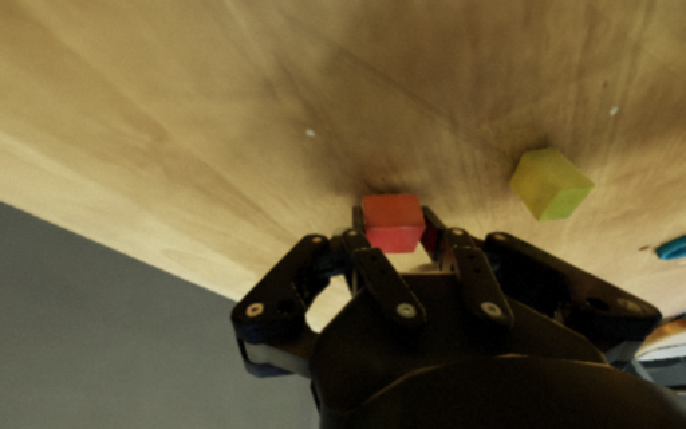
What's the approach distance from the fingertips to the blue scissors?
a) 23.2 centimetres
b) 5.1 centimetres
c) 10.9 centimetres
b
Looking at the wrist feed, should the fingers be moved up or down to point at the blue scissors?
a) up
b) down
b
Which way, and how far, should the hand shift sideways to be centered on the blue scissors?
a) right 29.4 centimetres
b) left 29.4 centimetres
a
